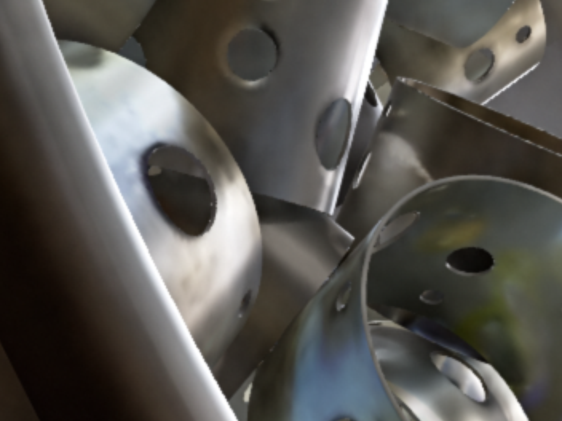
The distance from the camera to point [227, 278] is 29.1 cm.
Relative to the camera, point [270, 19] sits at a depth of 35.1 cm.
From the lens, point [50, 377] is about 18.1 cm away.
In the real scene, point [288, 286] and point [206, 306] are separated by 7.6 cm, point to point.
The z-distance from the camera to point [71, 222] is 18.3 cm.
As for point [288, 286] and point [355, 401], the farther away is point [288, 286].
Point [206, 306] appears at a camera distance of 28.1 cm.
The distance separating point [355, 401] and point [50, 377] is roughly 12.2 cm.
